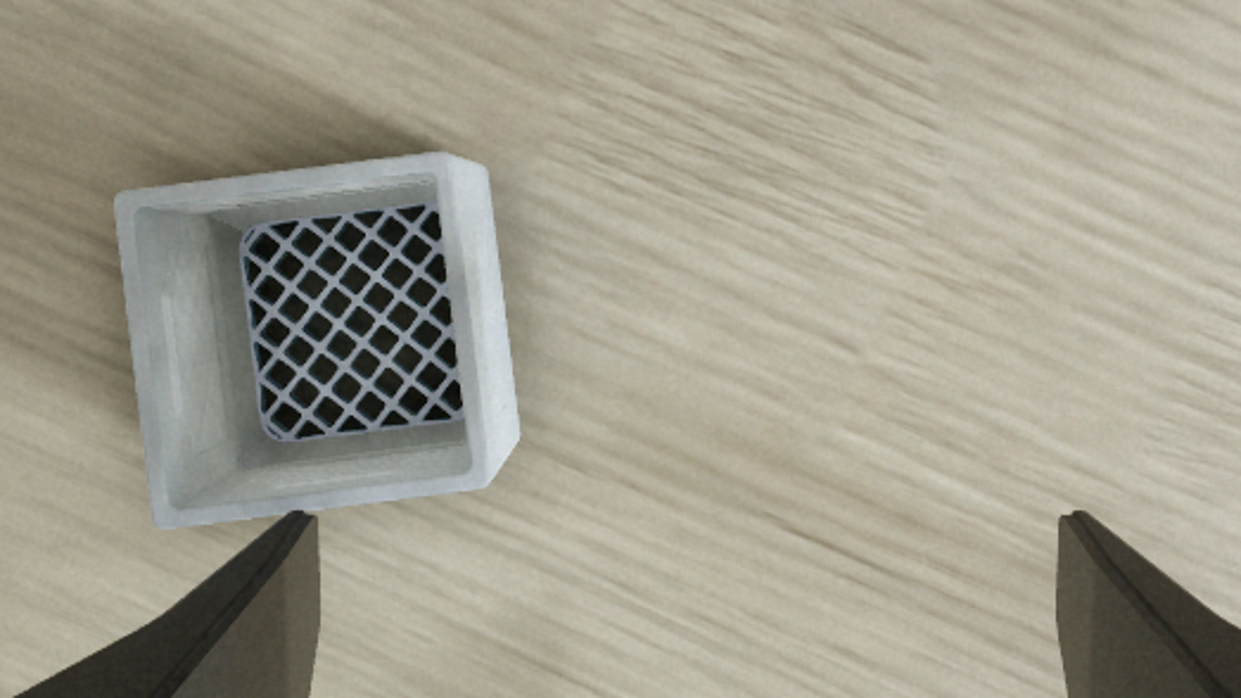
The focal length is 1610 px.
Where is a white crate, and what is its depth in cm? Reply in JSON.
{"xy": [174, 226], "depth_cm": 19.8}
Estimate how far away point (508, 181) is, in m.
0.223
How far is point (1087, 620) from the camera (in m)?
0.149
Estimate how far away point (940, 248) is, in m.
0.223
